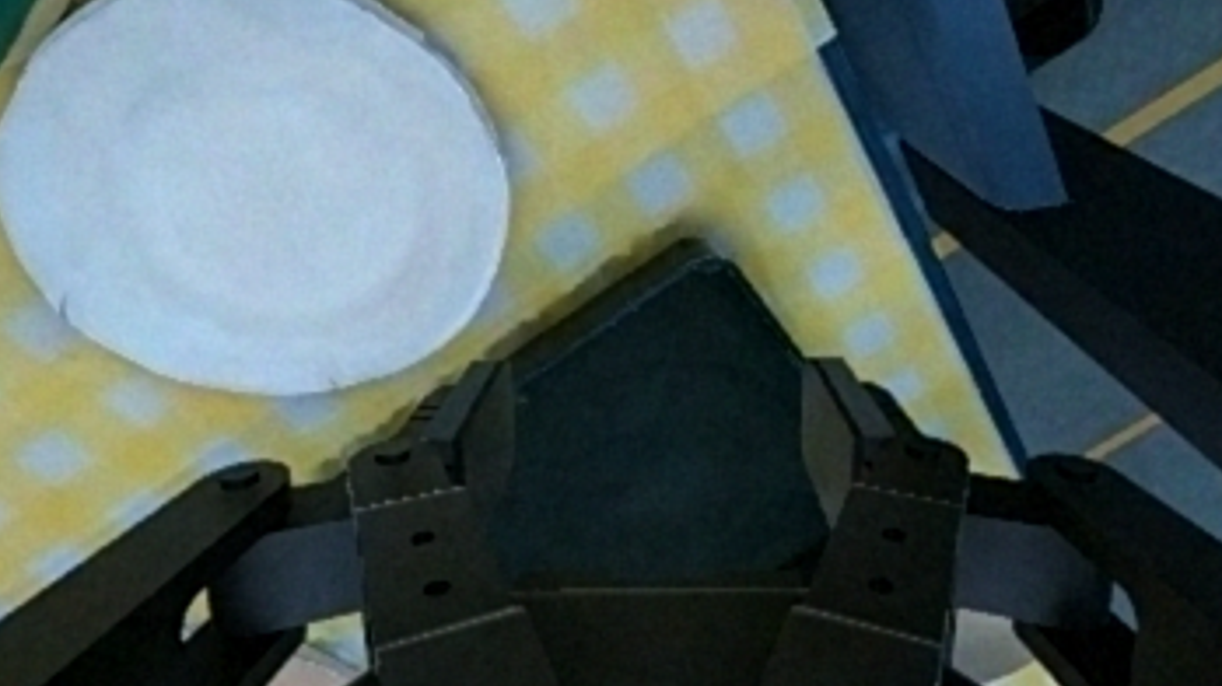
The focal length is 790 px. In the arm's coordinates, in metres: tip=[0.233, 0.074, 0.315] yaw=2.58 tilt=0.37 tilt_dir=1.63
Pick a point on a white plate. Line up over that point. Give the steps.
White plate: at (169, 201)
Spot straight below the gripper: (541, 64)
Gap right in the picture ≈ -0.167 m
Gap up in the picture ≈ -0.048 m
Picture right, in the arm's axes = (cos(yaw), sin(yaw)) = (cos(2.58), sin(2.58)) = (-0.846, 0.533)
Picture up, in the arm's axes = (-sin(yaw), cos(yaw)) = (-0.533, -0.846)
Move = gap right · picture right + gap up · picture up = -0.167 · (-0.846, 0.533) + (-0.048) · (-0.533, -0.846) = (0.167, -0.048) m
New position = tip + move = (0.233, 0.074) + (0.167, -0.048) = (0.400, 0.026) m
Distance to move = √(0.167² + (-0.048)²) = 0.174 m
Lined up before moving (within 0.02 m)? 0.174 ≥ 0.02, so no
